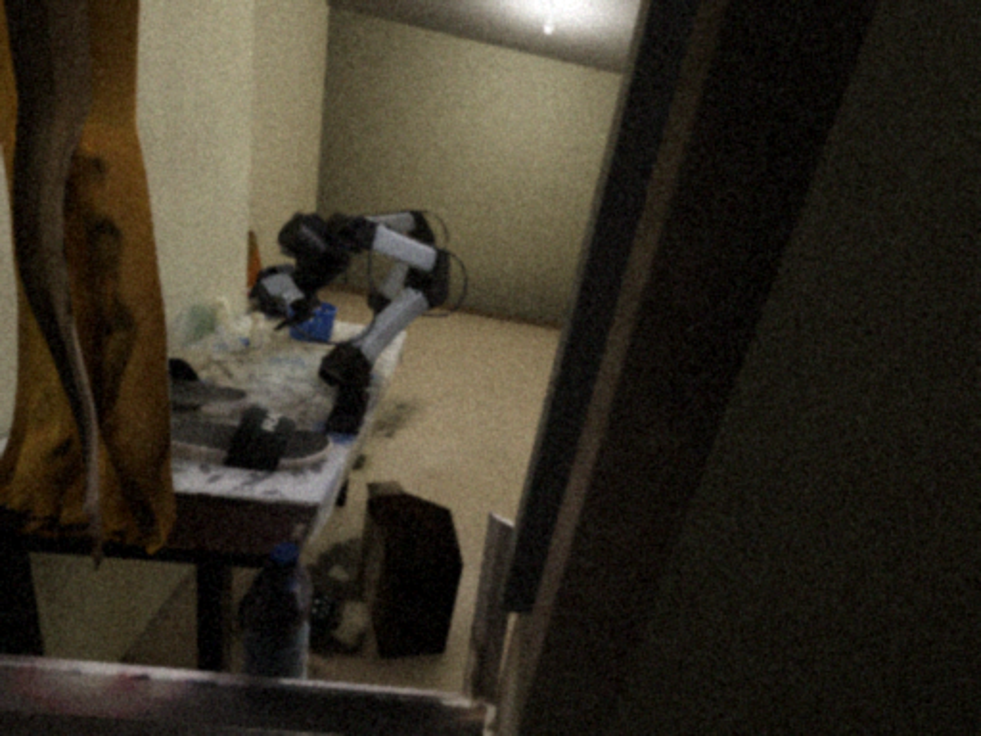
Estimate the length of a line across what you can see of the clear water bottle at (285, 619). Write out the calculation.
True span ≈ 7.5 cm
Opposite edges: (245, 617), (308, 621)
Span in pixels = √((308 − 245)² + (621 − 617)²) = 63 px
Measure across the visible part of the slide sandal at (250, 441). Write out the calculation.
True span ≈ 11.1 cm
Opposite edges: (247, 469), (256, 404)
Span in pixels = √((256 − 247)² + (469 − 404)²) = 66 px
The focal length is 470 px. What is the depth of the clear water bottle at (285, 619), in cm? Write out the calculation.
Distance = focal length × true span ÷ span in pixels = 470 × 7.5 ÷ 63 = 56.0 cm
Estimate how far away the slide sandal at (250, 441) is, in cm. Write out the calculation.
Distance = focal length × true span ÷ span in pixels = 470 × 11.1 ÷ 66 = 79.0 cm
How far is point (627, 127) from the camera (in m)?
0.34
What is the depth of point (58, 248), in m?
0.47
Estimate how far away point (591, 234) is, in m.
0.37
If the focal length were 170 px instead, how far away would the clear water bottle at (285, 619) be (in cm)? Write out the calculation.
Distance = focal length × true span ÷ span in pixels = 170 × 7.5 ÷ 63 = 20.2 cm
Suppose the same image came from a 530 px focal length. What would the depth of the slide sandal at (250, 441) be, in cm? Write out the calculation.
Distance = focal length × true span ÷ span in pixels = 530 × 11.1 ÷ 66 = 89.1 cm
